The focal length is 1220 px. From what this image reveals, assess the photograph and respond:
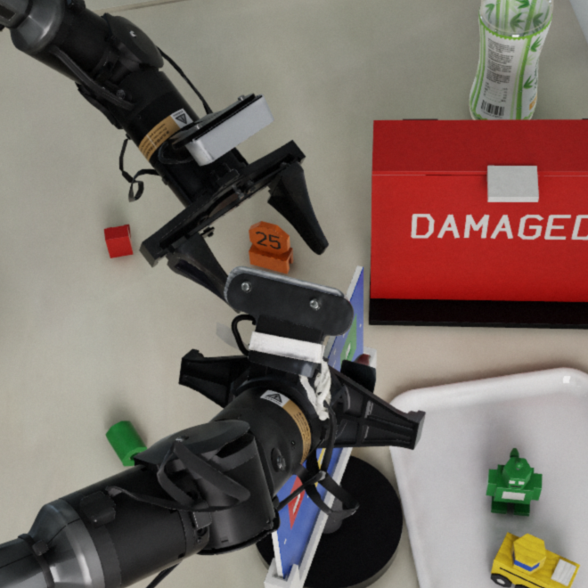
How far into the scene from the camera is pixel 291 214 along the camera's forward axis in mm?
1048

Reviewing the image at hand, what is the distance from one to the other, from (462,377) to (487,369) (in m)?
0.025

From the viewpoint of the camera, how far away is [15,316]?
47.42 inches

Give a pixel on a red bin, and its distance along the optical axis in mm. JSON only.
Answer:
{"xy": [507, 236], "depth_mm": 1098}

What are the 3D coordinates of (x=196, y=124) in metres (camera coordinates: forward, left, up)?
(1.002, 0.080, 0.138)

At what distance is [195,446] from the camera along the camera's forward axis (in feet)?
2.089

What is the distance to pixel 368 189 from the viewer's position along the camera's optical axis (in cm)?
127.7

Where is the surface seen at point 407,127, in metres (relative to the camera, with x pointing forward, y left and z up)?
(1.062, -0.097, 0.142)

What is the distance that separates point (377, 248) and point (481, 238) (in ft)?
0.306

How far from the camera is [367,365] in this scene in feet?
2.627

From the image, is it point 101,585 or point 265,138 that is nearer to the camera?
point 101,585

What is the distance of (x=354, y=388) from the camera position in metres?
0.781

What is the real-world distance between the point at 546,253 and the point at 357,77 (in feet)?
1.189

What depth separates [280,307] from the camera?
0.742 meters

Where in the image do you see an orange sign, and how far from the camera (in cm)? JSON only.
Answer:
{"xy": [267, 236], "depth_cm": 118.8}

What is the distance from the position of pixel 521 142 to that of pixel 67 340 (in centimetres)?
46.9

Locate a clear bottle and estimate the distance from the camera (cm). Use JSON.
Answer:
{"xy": [515, 57], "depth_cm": 121.6}

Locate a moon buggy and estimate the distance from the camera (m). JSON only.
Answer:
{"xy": [510, 559], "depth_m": 0.988}

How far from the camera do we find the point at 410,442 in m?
0.782
